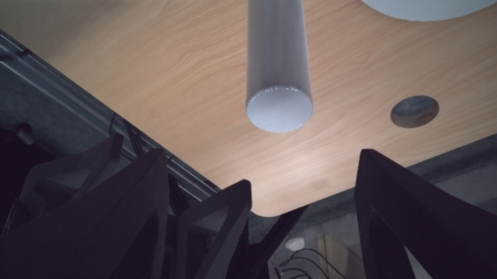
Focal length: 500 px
Operator: I want to know how far the white peg stand at (272, 24) is from the camera. A rough figure will do.
Robot: 16cm.
Operator: Left or right of the gripper: the point at (342, 104)?
Robot: Right.
Operator: Along the tool's pointing axis, how far past the tip is the point at (335, 26)? A rough figure will do.
Robot: 33cm.
Operator: How far would my fingertips travel in a straight line to get to the point at (15, 226)? A rough figure will do.
Robot: 15cm.
Operator: Along the approach axis only, how far from the fingertips to the point at (342, 104)? A rough figure will do.
Robot: 35cm.
Operator: The point at (335, 26) sits on which side of the fingers, left or right?
Robot: Right.
